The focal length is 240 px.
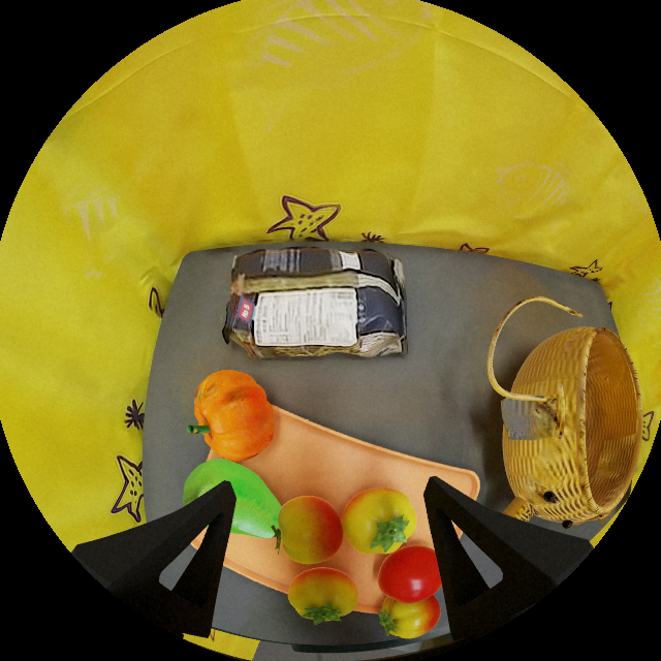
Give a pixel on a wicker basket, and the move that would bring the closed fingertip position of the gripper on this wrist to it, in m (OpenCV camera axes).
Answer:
(571, 421), offset (0.199, 0.003, 0.024)

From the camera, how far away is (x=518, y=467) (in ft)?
0.49

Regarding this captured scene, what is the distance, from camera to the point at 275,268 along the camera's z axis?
0.833 ft

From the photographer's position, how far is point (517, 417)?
159mm

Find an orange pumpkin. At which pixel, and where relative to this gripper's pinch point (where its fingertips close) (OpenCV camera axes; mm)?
(240,414), offset (-68, -9, 76)

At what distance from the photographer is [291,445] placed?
23.0 cm

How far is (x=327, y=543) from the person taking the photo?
137mm

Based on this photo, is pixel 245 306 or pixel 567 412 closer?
pixel 567 412

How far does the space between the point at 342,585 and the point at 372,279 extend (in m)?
0.32

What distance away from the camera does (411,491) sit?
0.678ft

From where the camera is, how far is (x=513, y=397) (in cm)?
14.7

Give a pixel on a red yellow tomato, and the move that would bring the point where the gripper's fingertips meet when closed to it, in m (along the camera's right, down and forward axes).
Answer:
[316, 592], offset (-0.012, 0.168, 0.033)

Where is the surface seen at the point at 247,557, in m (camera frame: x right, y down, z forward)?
(-0.097, 0.264, 0.171)

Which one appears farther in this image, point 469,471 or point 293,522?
point 469,471

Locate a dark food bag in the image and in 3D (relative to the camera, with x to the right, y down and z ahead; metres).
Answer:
(264, 303), at (-0.065, -0.027, 0.228)

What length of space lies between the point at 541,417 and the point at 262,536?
265mm

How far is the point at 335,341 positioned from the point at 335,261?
89 mm

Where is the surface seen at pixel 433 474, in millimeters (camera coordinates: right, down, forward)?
(115, 161, 213)

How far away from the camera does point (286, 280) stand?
239mm

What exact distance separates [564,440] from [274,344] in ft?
0.95

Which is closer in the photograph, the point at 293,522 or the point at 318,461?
the point at 293,522
